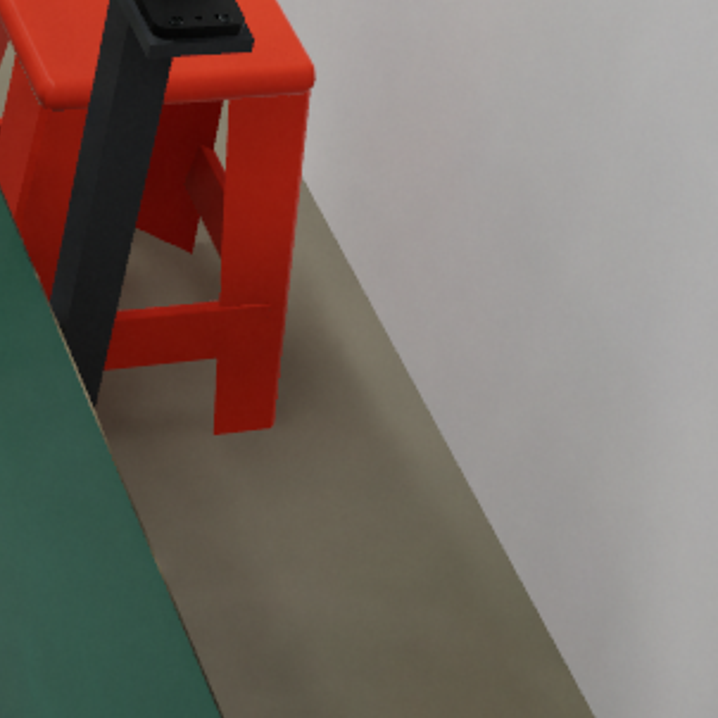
Checking: how far is the spot at pixel x=103, y=600 from my camera right now?
Approximately 1.38 m.
What's the as-the-crow-flies distance from the spot at pixel x=288, y=141 to the spot at pixel x=360, y=559?
approx 0.43 m
Can you measure the spot at pixel x=103, y=600 to the spot at pixel x=452, y=455?
About 1.27 m.
If I drew a straight line from the spot at pixel x=564, y=709 to the spot at pixel x=41, y=310, how long would it be?
~1.02 m
Along the viewing direction, how far away is the spot at pixel x=288, y=414?
I'd say 2.62 m.
